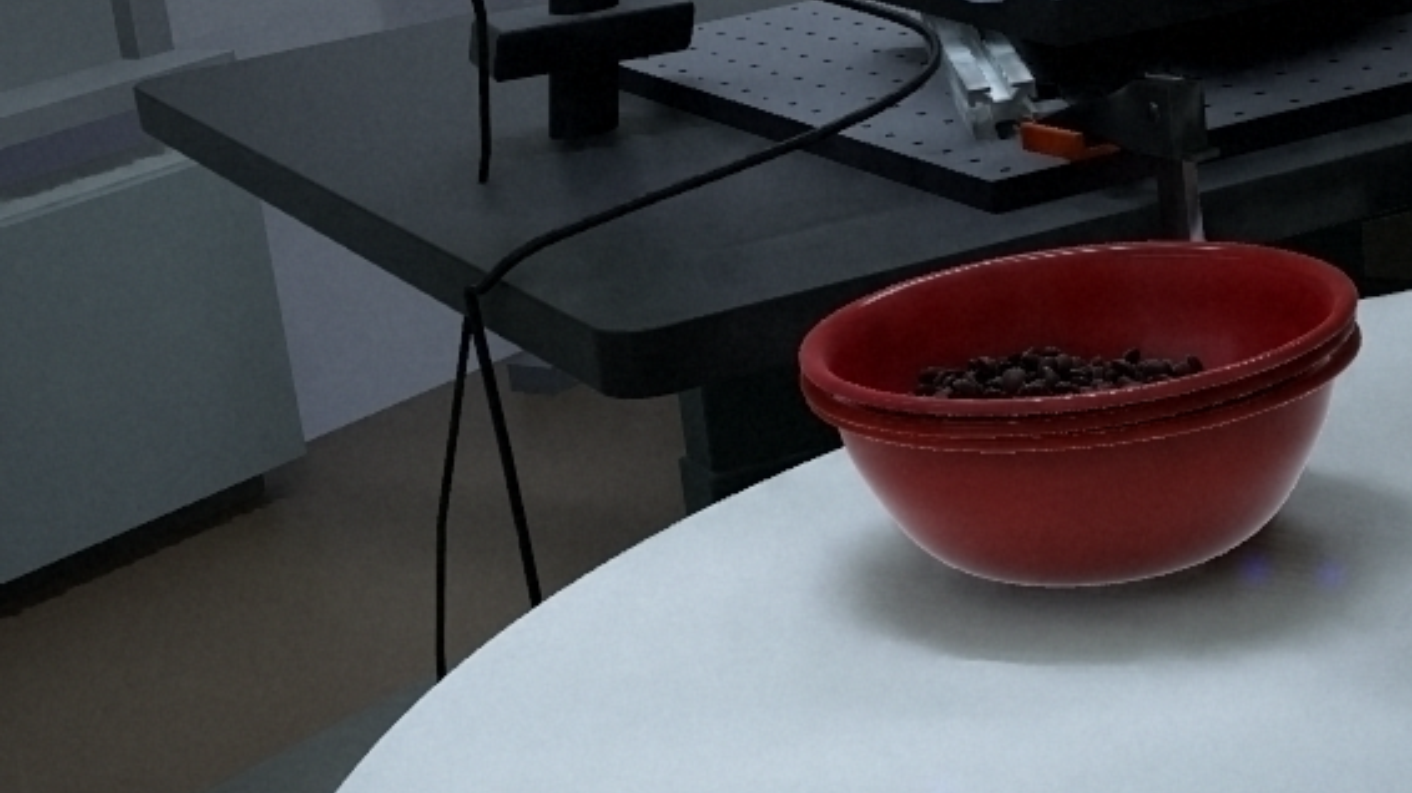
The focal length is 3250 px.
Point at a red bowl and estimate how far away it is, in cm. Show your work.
Position in the image: (1241, 332)
Edges: (798, 361), (1356, 299)
Apparent span = sqrt((1356 - 798)^2 + (361 - 299)^2) = 561 px
True span ≈ 16.2 cm
Depth = focal length * true span / apparent span = 3250 * 16.2 / 561 = 93.9 cm
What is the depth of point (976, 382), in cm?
98.0
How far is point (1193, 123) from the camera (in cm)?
116.4
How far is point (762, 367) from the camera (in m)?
1.14
